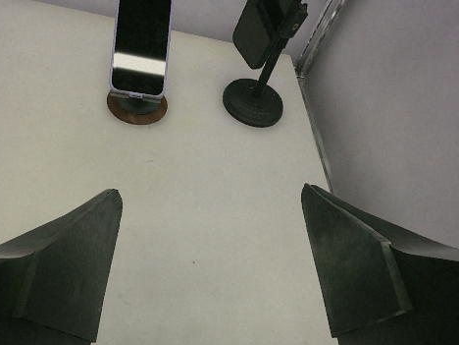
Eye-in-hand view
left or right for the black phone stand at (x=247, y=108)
Right.
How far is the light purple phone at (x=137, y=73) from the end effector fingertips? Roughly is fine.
0.33 m.
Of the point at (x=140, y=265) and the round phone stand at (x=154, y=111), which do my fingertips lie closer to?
The point at (x=140, y=265).
